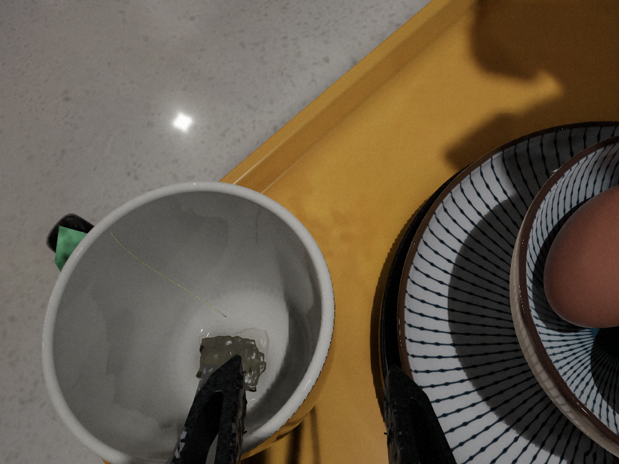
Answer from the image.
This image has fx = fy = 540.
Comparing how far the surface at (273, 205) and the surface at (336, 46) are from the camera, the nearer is the surface at (273, 205).
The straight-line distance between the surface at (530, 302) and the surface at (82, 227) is 6.5 in.
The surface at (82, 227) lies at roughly 7.5 in from the camera.
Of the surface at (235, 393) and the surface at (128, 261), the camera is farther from the surface at (128, 261).
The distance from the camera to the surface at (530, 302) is 7.9 in.
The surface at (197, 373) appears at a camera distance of 9.2 in.
